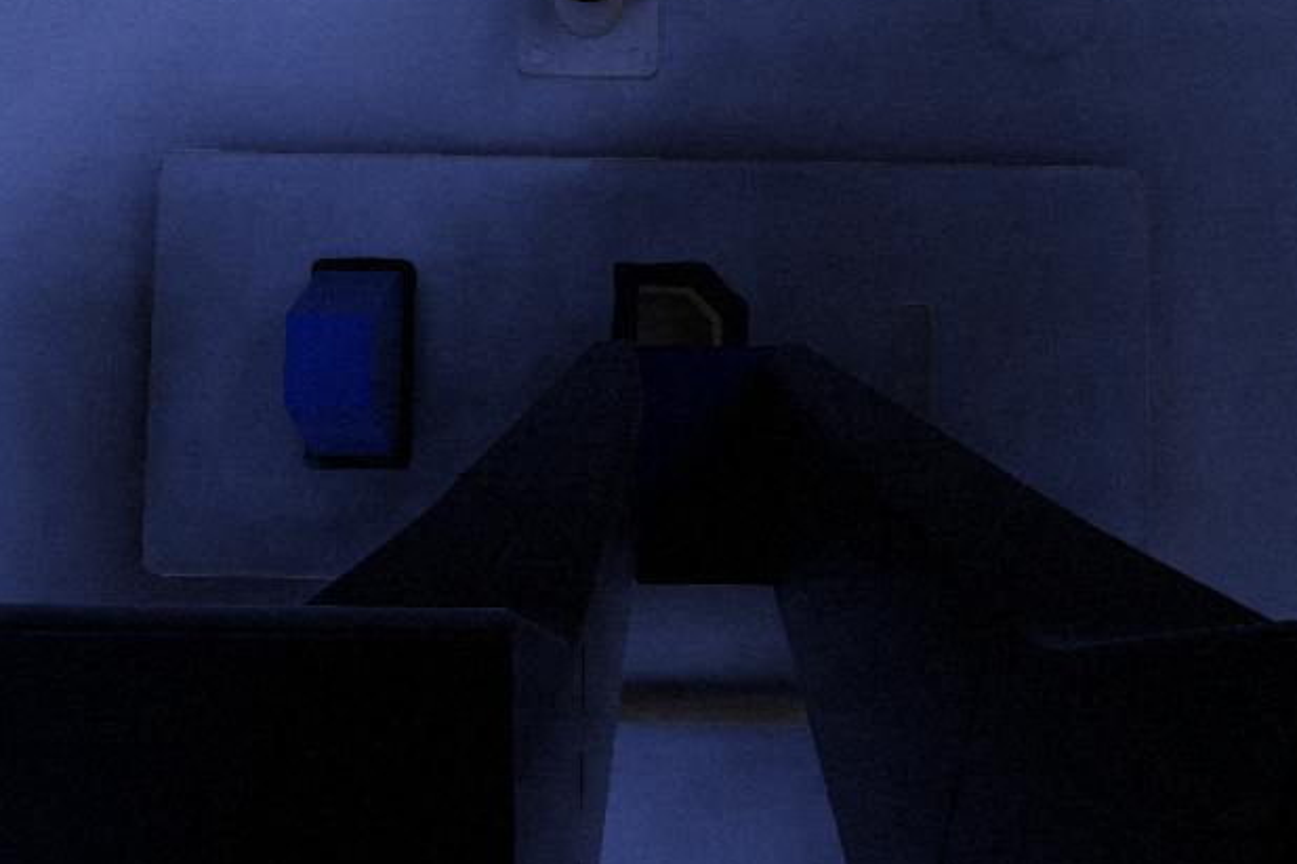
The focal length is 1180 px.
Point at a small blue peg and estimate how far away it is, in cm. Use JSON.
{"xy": [358, 387], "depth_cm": 12.1}
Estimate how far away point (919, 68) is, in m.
0.15
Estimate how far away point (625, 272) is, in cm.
13.8
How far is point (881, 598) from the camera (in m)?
0.08
